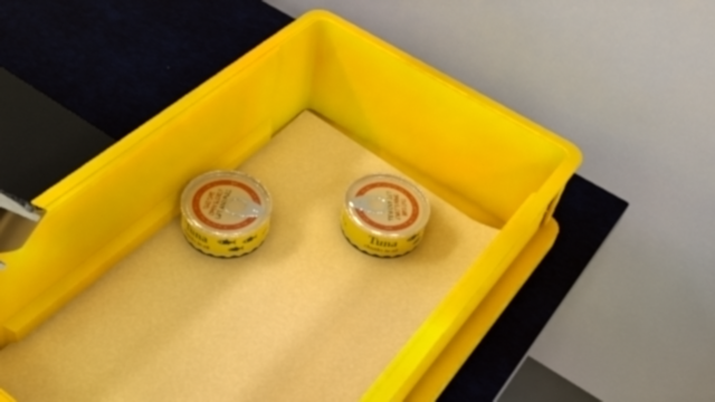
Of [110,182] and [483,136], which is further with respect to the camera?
[483,136]

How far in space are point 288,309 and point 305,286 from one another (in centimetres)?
2.7

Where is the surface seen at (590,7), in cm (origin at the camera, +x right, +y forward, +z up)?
(21.4, 83.6, 17.8)

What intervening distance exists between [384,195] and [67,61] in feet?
1.15

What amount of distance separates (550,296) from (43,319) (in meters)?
0.41

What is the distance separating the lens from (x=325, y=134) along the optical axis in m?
0.85

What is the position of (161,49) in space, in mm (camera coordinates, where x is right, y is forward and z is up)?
(-198, 918, 153)

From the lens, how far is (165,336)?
68.2 centimetres

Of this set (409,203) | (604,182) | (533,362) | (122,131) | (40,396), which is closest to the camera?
(40,396)

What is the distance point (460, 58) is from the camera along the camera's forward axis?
3.130 ft

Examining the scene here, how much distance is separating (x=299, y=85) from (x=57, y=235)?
293 mm

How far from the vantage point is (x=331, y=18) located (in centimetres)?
81.0

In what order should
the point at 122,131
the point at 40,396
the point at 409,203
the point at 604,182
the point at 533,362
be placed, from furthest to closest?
1. the point at 533,362
2. the point at 604,182
3. the point at 122,131
4. the point at 409,203
5. the point at 40,396

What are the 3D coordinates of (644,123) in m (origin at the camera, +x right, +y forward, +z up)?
(0.275, 0.873, 0.075)

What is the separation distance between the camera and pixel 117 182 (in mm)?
667

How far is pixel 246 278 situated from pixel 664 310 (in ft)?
1.64

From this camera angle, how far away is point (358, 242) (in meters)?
0.76

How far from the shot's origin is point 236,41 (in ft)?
3.10

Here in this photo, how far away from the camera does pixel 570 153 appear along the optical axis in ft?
2.40

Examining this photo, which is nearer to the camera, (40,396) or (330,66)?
(40,396)

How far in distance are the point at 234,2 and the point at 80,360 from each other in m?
0.47

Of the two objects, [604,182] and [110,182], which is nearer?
[110,182]

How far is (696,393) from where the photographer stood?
1.03 meters
